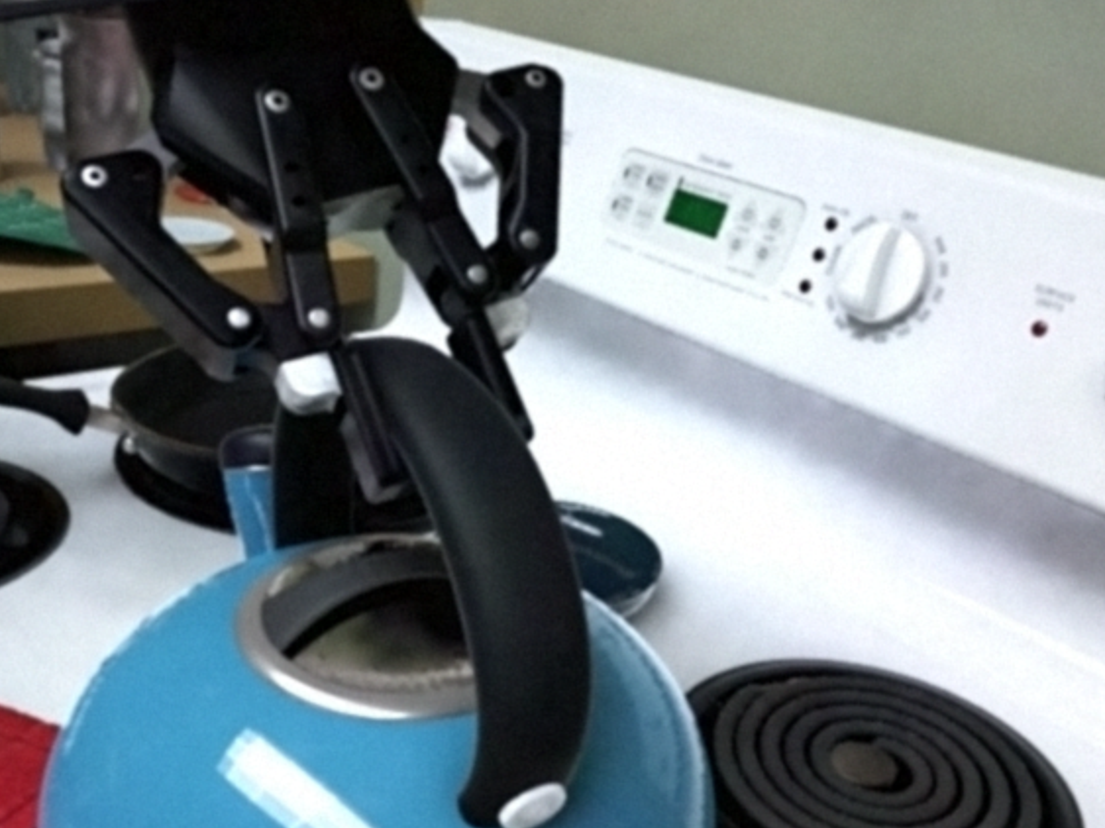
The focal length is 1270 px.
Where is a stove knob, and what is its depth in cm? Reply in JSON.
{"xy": [870, 259], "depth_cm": 64.6}
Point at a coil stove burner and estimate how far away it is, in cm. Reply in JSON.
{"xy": [858, 805], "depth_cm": 53.5}
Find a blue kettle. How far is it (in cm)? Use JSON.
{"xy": [236, 797], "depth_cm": 31.5}
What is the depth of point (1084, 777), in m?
0.59
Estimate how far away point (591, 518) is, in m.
0.74
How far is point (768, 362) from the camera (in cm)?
70.8
